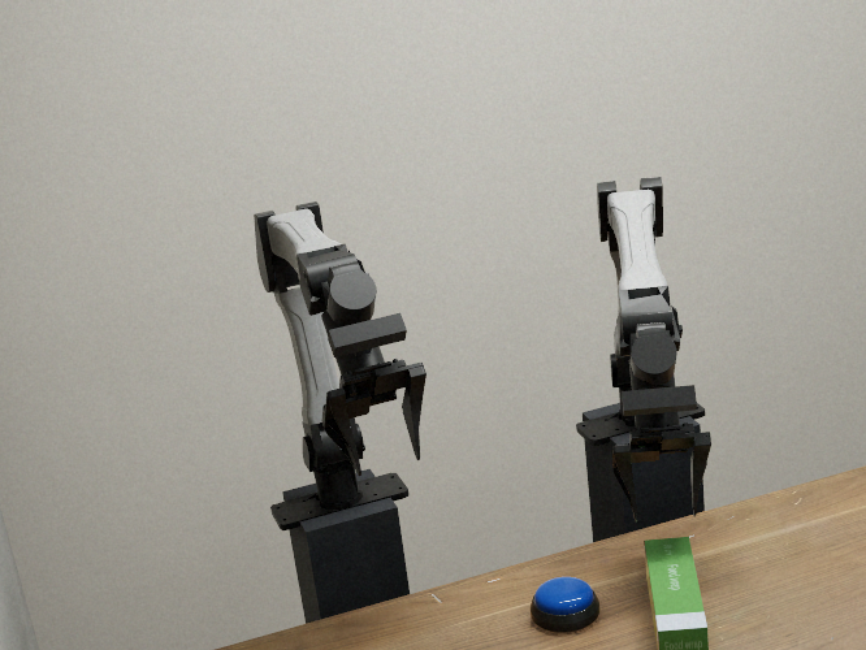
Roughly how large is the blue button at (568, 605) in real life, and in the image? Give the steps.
Actual span ≈ 8.7 cm
Edges: (530, 605), (599, 605)
Apparent span = 599 - 530 = 69 px
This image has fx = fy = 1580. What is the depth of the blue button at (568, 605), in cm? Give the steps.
Distance from the camera = focal length × actual span / apparent span = 1580 × 8.7 / 69 = 199.2 cm
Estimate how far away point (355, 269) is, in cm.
192.8
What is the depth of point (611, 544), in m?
2.157
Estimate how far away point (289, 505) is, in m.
2.352
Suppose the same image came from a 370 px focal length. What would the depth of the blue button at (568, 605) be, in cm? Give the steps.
Distance from the camera = focal length × actual span / apparent span = 370 × 8.7 / 69 = 46.7 cm
